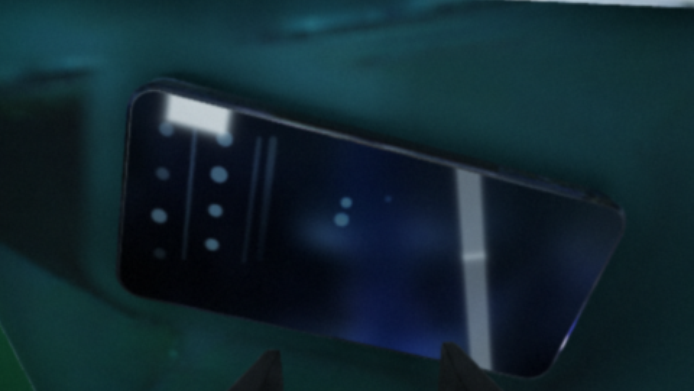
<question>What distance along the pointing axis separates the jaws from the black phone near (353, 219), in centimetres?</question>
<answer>Estimated 6.0 centimetres.</answer>
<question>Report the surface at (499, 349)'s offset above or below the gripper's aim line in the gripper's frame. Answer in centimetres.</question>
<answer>The up/down offset of the surface at (499, 349) from the tool axis, in the gripper's own frame, is 4.7 centimetres down.</answer>
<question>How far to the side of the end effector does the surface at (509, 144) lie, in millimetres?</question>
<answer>For the surface at (509, 144): 50 millimetres to the right.</answer>
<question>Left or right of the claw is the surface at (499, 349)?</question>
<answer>Right.</answer>
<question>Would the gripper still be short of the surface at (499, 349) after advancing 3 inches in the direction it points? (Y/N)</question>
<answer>N</answer>
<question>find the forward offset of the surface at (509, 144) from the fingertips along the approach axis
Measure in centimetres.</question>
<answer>7.3 centimetres along the approach axis.</answer>
